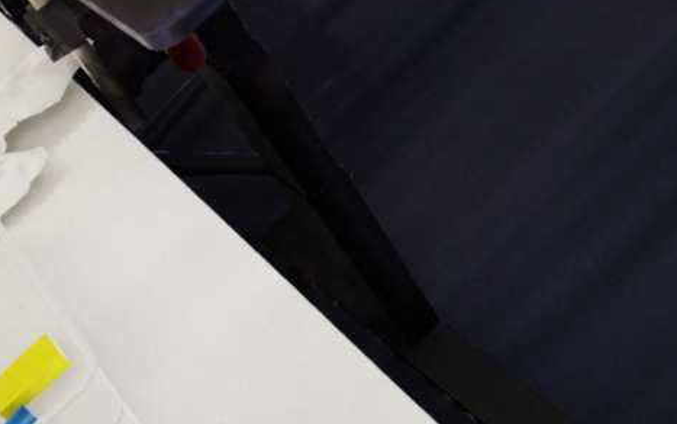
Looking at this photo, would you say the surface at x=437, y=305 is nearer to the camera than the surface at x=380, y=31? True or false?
true
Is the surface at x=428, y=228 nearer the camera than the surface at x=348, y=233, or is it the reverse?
the surface at x=348, y=233
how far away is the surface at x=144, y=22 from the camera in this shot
0.67 m
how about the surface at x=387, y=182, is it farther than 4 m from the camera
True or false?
false
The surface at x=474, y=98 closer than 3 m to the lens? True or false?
true
